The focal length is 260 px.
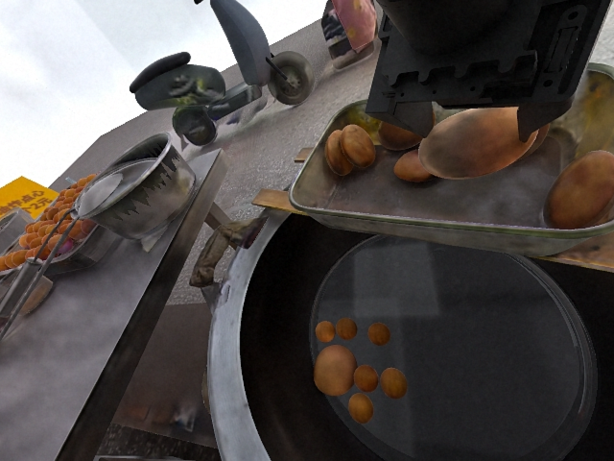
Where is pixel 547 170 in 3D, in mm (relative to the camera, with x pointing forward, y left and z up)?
(329, -290, 72)

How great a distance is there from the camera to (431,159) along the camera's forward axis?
0.231 meters

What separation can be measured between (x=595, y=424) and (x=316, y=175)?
1.510 feet

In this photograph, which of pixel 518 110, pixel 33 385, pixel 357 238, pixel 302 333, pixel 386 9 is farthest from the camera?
pixel 357 238

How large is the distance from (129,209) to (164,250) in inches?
3.15

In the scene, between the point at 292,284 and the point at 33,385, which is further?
the point at 292,284

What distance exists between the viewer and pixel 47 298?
460 millimetres

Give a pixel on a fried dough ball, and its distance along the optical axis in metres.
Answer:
[361, 408], 0.386 metres

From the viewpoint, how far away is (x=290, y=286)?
1.750ft

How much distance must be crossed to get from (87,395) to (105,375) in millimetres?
22

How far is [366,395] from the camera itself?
0.408 m

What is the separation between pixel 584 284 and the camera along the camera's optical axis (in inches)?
14.95

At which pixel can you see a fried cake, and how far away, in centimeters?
(571, 200), 25.1 centimeters

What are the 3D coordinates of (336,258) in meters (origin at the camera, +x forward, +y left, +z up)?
(0.589, -0.063, -0.065)

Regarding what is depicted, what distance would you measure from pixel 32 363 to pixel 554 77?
2.044 feet

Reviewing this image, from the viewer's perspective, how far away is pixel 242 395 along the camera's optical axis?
1.139 feet

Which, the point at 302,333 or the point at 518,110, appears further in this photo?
the point at 302,333

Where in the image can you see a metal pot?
(160, 196)

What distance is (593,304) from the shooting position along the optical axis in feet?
1.206

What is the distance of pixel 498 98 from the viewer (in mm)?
149
